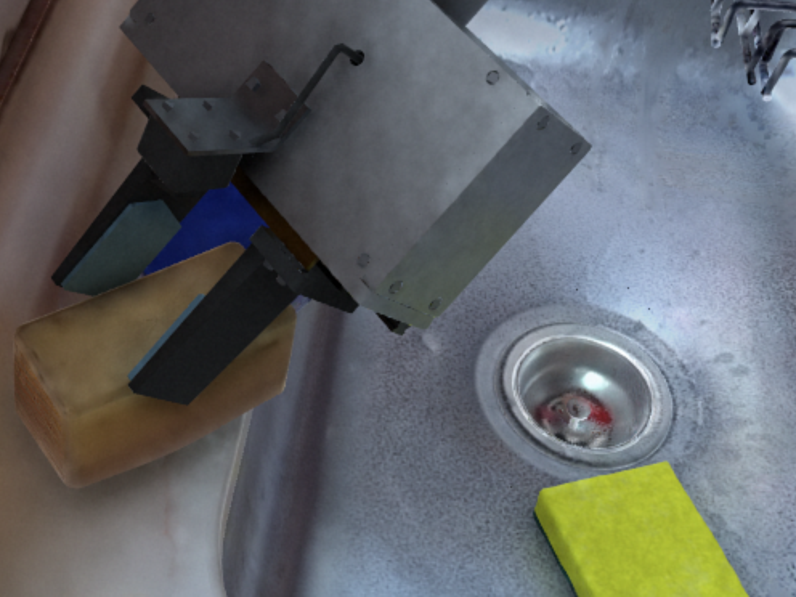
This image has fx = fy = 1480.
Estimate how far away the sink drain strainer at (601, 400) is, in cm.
80.9
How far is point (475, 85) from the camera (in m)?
0.455
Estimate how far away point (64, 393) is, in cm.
49.4
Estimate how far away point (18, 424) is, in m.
0.558
